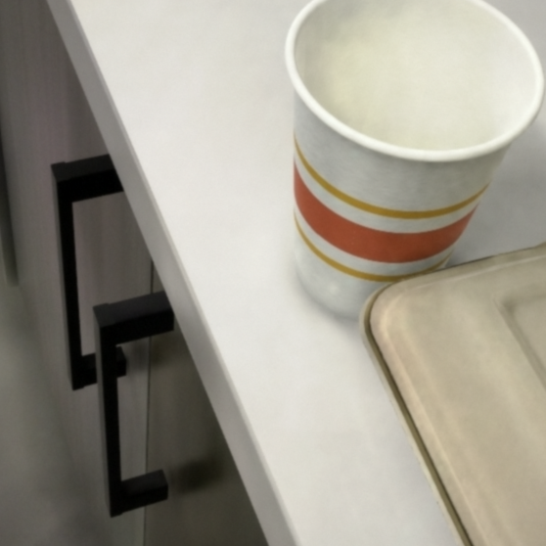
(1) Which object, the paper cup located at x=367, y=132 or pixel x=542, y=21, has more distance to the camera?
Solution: pixel x=542, y=21
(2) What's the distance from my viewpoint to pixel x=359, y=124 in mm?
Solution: 466 mm
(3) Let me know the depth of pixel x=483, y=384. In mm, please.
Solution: 374 mm
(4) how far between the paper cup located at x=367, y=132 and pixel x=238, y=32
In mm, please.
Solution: 125 mm
